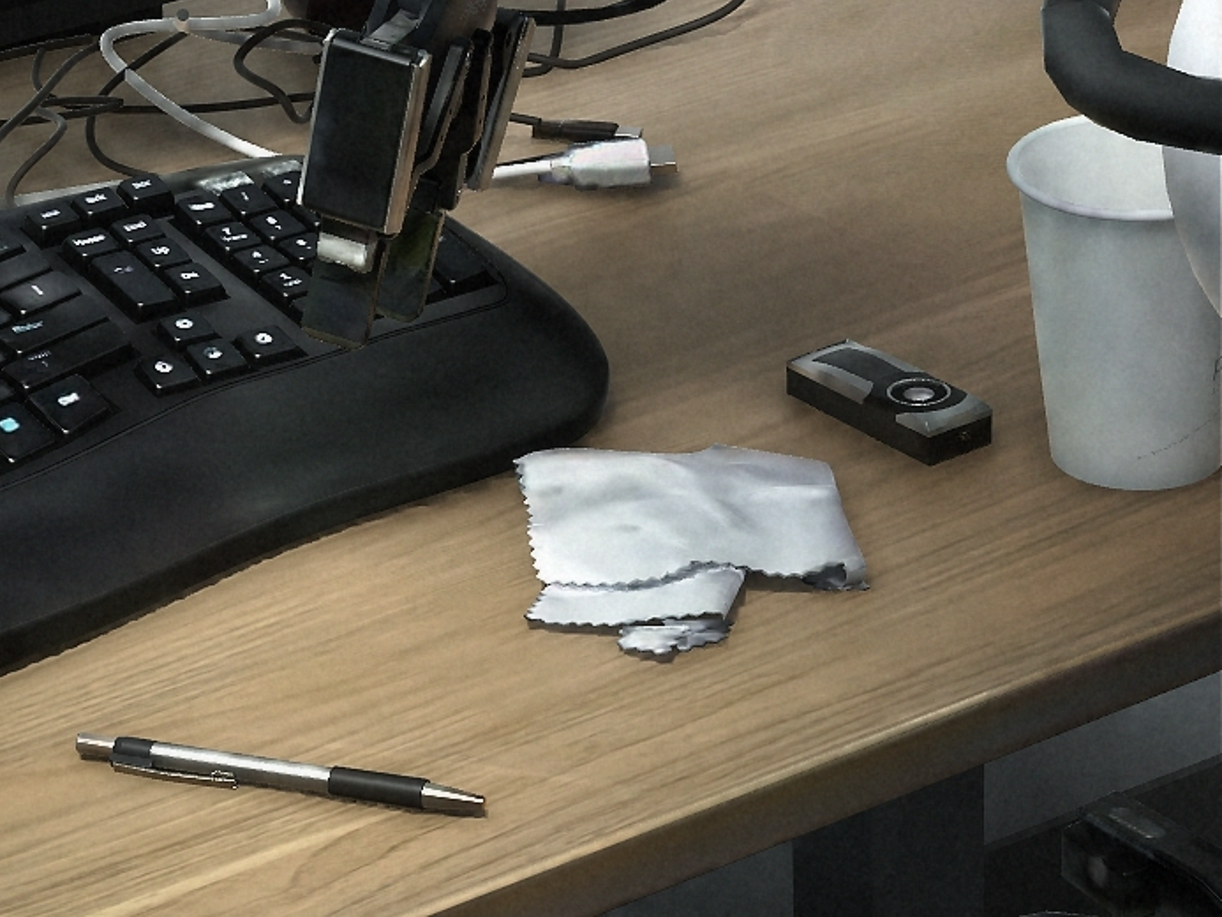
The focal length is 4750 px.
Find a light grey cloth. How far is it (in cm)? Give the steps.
Location: (690, 524)
Opposite edges: (530, 553), (856, 542)
Size in pixels = √((856 - 530)² + (553 - 542)²) = 326 px
Real size ≈ 10.6 cm
Distance = focal length × real size / size in pixels = 4750 × 10.6 / 326 = 154.4 cm
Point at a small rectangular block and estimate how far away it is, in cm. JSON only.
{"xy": [928, 422], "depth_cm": 160.6}
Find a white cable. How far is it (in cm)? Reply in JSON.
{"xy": [607, 171], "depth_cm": 183.6}
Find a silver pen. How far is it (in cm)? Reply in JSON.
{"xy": [133, 753], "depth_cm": 144.8}
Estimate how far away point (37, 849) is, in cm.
141.2
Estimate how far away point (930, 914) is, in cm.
231.9
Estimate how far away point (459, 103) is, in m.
1.539
